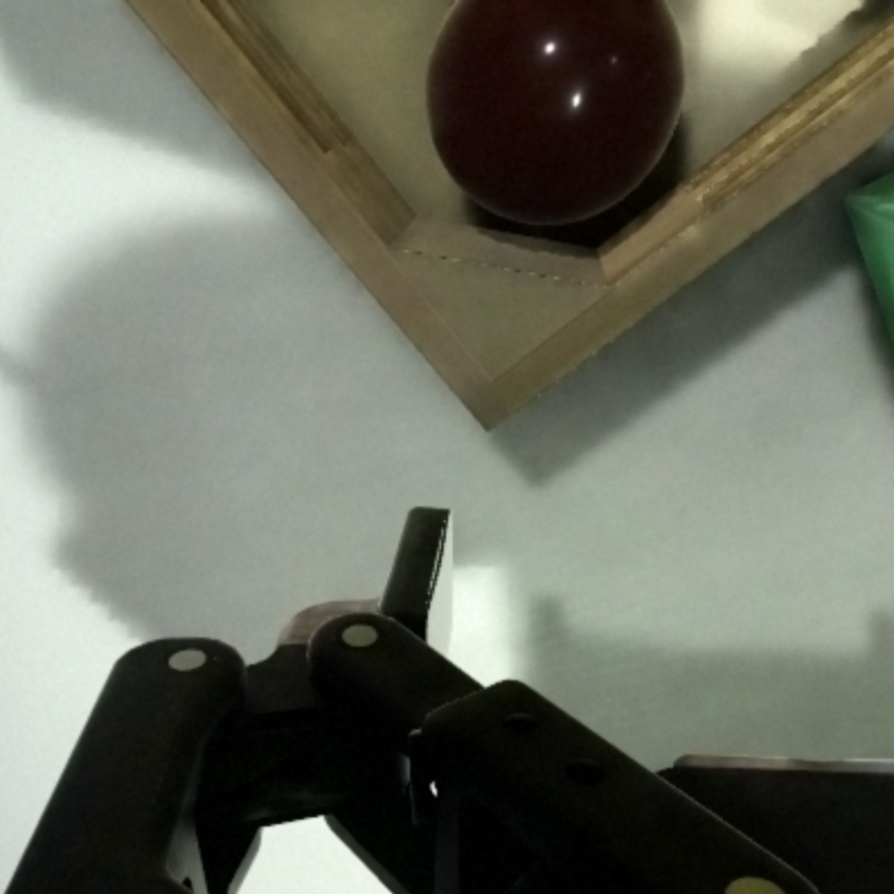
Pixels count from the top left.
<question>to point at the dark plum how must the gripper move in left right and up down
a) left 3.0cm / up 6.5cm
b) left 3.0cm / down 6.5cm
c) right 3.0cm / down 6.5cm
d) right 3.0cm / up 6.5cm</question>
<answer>a</answer>
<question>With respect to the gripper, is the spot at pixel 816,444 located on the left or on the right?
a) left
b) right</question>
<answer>b</answer>
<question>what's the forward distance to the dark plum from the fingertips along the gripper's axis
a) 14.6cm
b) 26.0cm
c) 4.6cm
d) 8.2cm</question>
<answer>c</answer>
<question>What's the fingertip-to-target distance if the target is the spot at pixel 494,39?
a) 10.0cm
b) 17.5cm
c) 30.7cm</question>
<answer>a</answer>
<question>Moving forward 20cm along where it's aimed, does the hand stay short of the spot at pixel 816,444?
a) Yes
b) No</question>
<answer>b</answer>
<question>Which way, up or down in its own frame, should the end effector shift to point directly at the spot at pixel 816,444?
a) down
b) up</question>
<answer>a</answer>
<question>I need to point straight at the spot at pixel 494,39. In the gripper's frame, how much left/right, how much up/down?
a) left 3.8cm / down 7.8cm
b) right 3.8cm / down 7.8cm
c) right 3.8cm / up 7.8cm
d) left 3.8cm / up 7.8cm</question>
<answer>d</answer>
